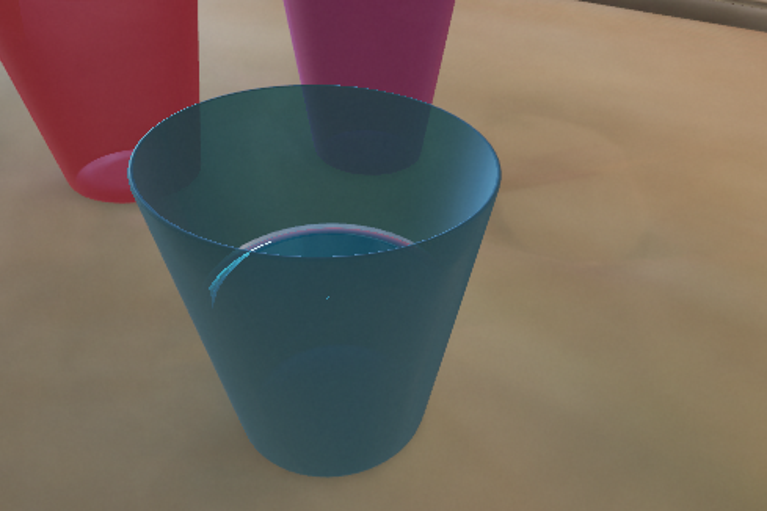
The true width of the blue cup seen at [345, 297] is seven centimetres.
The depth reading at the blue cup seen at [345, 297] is eleven centimetres.
